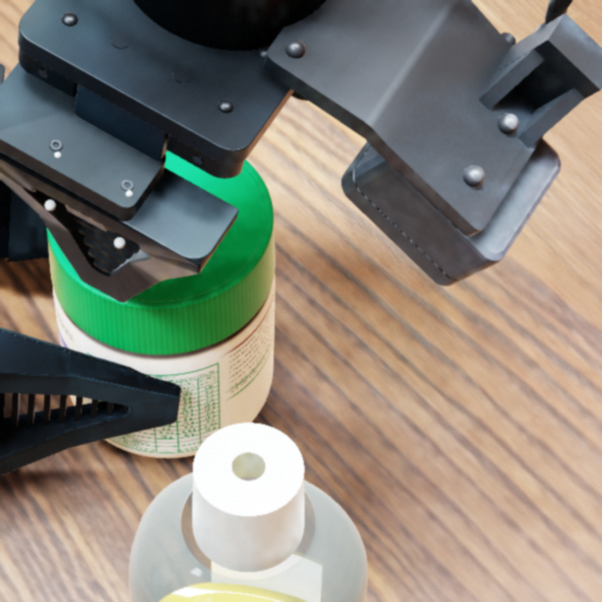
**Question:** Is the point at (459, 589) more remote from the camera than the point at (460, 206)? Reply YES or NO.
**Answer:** YES

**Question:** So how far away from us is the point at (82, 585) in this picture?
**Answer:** Approximately 730 mm.

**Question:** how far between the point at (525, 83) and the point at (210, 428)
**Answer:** About 186 mm, straight-line.

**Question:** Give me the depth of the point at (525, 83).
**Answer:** 607 mm from the camera.

